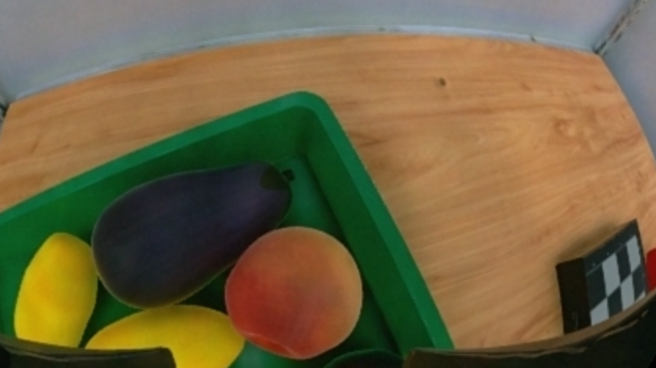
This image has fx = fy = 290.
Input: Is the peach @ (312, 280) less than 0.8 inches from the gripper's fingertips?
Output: no
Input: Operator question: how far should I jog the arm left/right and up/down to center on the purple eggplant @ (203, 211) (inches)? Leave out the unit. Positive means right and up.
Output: (-1.8, 1.0)
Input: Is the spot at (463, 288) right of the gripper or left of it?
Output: right
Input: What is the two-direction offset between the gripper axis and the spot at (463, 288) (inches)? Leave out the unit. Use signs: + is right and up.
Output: (5.4, -2.2)
